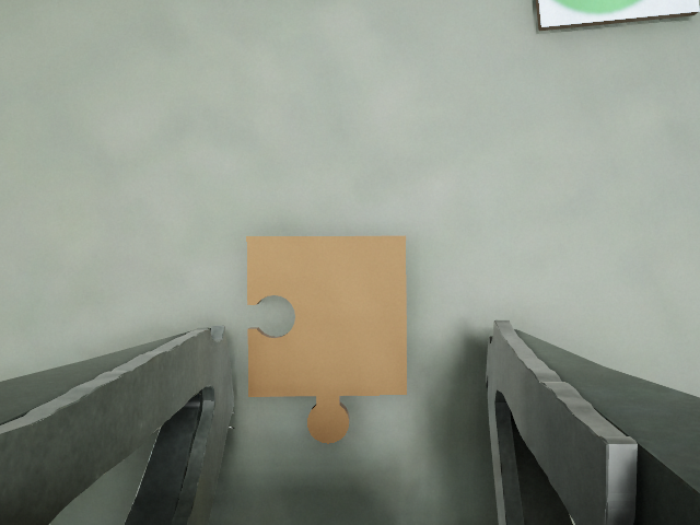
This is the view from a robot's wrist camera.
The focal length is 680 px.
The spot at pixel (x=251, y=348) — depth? approximately 128 mm
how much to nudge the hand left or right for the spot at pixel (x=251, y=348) left 21 mm
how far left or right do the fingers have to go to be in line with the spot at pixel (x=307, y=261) left 10 mm
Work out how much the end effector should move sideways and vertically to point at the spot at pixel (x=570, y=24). right 39 mm; up 53 mm
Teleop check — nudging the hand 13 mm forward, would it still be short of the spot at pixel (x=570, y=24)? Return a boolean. true
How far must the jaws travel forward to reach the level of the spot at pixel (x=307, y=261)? approximately 13 mm
